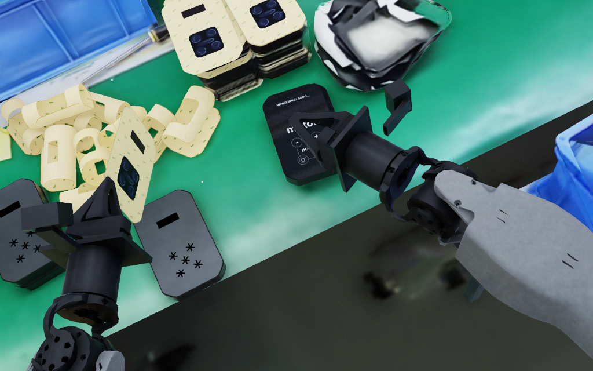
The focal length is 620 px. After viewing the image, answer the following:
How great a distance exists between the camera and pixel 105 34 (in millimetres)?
1027

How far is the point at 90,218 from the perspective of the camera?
0.68 metres

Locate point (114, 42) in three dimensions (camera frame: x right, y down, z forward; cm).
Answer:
(-30.1, -23.7, 103.2)

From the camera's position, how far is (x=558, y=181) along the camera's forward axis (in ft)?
3.04

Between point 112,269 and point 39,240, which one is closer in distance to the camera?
point 112,269

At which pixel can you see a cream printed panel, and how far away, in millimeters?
(135,137), 824 millimeters

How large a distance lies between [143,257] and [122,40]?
18.99 inches

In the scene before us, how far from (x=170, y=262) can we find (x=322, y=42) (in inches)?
15.13

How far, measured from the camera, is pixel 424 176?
69.3 centimetres

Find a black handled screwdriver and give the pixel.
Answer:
(161, 29)

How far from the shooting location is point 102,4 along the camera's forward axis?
98.3 centimetres

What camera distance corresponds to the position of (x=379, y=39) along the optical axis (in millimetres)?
905

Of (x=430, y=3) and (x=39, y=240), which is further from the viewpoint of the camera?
(x=430, y=3)

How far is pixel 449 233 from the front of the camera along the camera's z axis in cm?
67.9

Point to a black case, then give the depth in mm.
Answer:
(194,259), 842 mm

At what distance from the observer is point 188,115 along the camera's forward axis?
3.148 ft

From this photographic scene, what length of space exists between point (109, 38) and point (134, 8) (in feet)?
0.22

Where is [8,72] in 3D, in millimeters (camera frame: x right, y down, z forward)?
(-459, -180, 995)

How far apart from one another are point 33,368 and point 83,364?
56 mm

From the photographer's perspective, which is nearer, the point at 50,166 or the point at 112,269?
the point at 112,269
